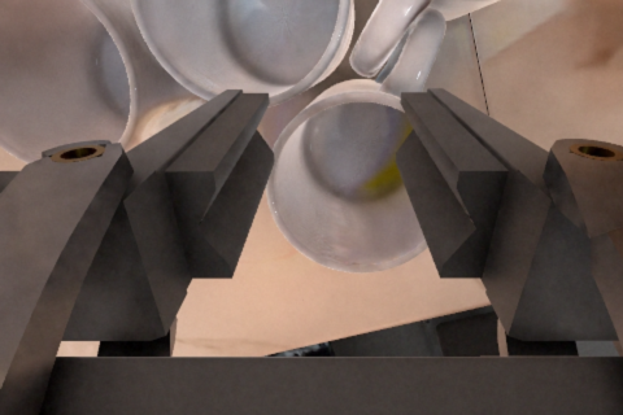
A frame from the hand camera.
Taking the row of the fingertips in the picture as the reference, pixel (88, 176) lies below it.
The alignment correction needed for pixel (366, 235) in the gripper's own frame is 1.7 centimetres to the right and 7.6 centimetres down.
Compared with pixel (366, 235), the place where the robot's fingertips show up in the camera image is higher.
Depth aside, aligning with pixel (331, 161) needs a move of 0.2 centimetres to the left and 5.8 centimetres down.
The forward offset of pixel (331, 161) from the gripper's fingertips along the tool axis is 11.7 centimetres.
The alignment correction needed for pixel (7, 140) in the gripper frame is 14.4 centimetres to the left and 2.0 centimetres down.
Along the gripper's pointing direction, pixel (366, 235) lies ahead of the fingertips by 5.7 centimetres.
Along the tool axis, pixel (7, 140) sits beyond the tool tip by 4.8 centimetres.
